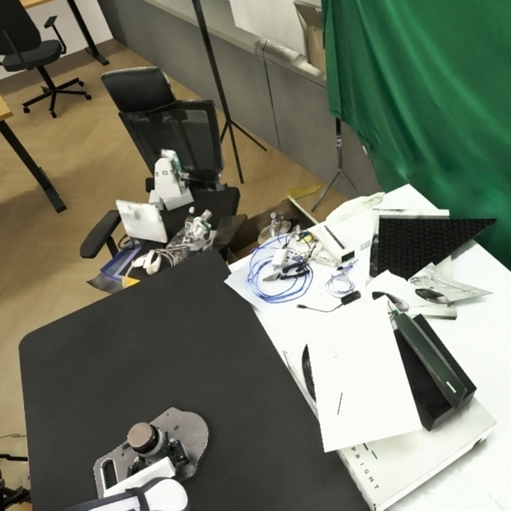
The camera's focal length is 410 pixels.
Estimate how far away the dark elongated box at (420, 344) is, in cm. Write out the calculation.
Physical size ≈ 22.0 cm
Edge pixels: (399, 314), (461, 400)
Size in pixels = √((461 - 399)² + (400 - 314)²) = 106 px
Depth = focal length × physical size / size in pixels = 410 × 22.0 / 106 = 85.1 cm
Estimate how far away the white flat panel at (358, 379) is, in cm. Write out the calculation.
Physical size ≈ 29.7 cm
Edge pixels: (343, 313), (373, 440)
Size in pixels = √((373 - 343)² + (440 - 313)²) = 130 px
Depth = focal length × physical size / size in pixels = 410 × 29.7 / 130 = 93.7 cm
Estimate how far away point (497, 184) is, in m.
1.325
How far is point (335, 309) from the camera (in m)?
1.302
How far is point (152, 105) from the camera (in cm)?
170.9
